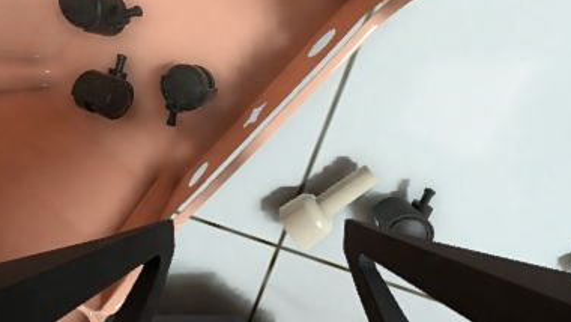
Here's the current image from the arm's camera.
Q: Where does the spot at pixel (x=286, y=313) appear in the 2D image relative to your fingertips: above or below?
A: below
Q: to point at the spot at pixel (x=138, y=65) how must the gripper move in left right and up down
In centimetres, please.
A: left 10.8 cm, up 8.1 cm
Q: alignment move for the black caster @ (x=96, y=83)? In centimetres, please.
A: left 12.8 cm, up 6.4 cm
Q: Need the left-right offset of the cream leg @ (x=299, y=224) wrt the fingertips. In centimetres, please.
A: right 3.5 cm
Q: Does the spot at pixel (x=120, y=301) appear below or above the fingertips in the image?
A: below
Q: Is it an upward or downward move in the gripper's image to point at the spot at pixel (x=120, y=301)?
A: down
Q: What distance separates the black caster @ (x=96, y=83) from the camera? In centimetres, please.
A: 18.8 cm
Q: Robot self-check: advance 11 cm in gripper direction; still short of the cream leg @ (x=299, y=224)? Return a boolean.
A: false
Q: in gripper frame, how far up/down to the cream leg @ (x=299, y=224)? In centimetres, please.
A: down 5.1 cm
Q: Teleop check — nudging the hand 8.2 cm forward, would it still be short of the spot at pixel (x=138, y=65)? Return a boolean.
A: true
